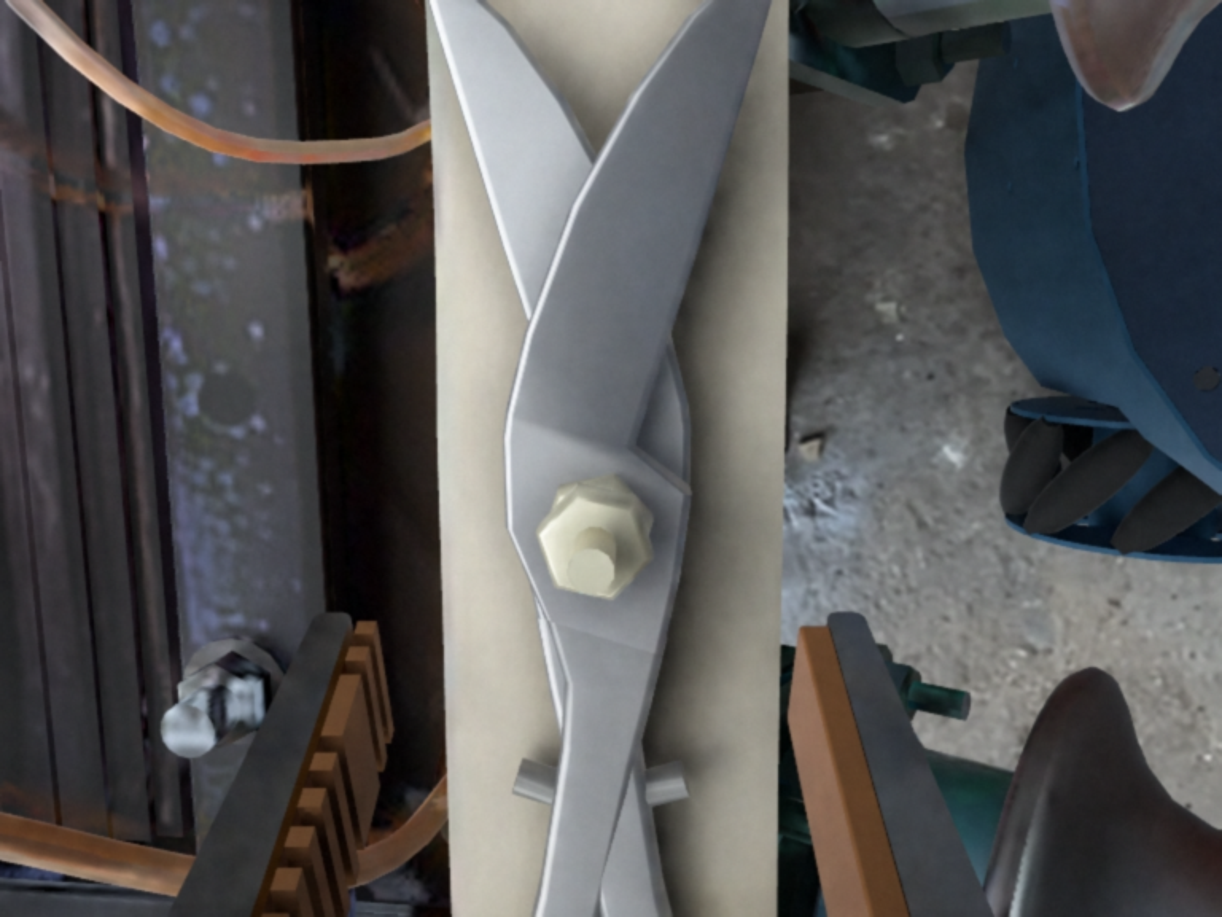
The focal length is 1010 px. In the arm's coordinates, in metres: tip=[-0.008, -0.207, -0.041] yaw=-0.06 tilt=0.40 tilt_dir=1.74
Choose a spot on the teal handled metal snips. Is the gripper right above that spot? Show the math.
Teal handled metal snips: pixel (570, 491)
Where the gripper would land: (605, 622)
Error right in the image ≈ -0.004 m
Error up in the image ≈ 0.019 m
Image right, in the arm's axes = (cos(yaw), sin(yaw)) = (cos(-0.06), sin(-0.06)) = (0.998, -0.060)
Image up, in the arm's axes = (-sin(yaw), cos(yaw)) = (0.060, 0.998)
Move = error right * image right + error up * image up = -0.004 * (0.998, -0.060) + 0.019 * (0.060, 0.998) = (-0.003, 0.019) m
Target = tip + move = (-0.008, -0.207) + (-0.003, 0.019) = (-0.011, -0.188) m
Length of the move = sqrt((-0.003)^2 + 0.019^2) = 0.019 m
Lined up (within 0.02 m)? 0.019 < 0.02, so yes
